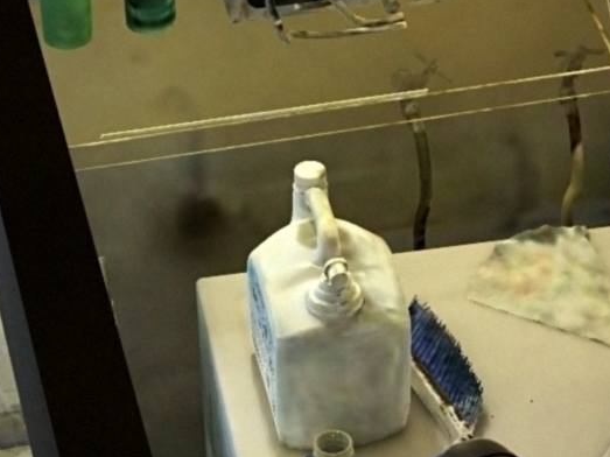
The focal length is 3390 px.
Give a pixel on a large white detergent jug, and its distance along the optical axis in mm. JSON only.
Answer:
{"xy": [359, 365], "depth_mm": 3869}

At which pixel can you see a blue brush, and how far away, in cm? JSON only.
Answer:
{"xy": [447, 370], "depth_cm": 401.1}

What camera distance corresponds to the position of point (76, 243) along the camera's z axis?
1826 millimetres

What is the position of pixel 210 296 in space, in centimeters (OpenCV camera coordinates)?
(-11.7, 8.4, 418.4)

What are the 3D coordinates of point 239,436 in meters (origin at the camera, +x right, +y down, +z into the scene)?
(-0.077, 0.244, 3.974)

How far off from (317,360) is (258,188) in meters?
0.67

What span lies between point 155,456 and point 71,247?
2.93 m

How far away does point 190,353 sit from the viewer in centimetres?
463.3

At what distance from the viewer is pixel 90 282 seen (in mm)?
1798

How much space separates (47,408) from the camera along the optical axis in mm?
1721

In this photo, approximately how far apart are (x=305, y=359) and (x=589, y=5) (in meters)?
0.64

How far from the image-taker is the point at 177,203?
4.47 m

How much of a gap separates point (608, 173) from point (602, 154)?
35 millimetres

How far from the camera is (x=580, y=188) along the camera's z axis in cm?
442.8

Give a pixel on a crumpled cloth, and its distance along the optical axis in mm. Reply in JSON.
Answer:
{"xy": [567, 290], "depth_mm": 4162}

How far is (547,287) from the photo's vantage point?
416.8 centimetres

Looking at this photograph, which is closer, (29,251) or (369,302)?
(29,251)

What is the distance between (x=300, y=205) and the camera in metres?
3.97

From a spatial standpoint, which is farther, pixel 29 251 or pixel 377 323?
pixel 377 323
